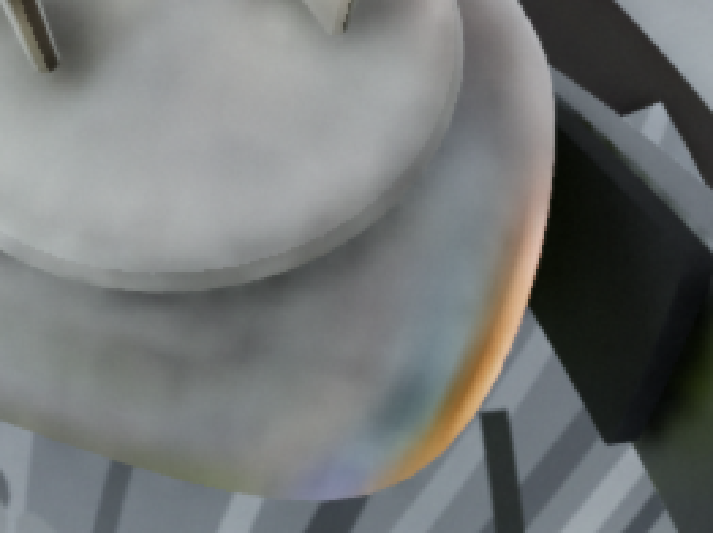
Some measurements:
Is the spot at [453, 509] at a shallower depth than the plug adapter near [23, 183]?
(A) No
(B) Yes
A
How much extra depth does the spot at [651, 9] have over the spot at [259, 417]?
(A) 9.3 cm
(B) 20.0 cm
B
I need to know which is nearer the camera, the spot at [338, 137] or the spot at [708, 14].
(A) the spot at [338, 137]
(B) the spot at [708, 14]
A
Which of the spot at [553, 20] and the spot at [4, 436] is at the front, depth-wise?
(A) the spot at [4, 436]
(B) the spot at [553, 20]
A
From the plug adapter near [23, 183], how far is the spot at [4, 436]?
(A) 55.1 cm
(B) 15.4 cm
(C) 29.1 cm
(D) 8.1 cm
B
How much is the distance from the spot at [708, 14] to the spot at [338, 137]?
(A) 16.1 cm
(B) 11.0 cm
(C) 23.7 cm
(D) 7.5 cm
C
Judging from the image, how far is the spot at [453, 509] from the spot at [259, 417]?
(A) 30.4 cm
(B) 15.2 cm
B
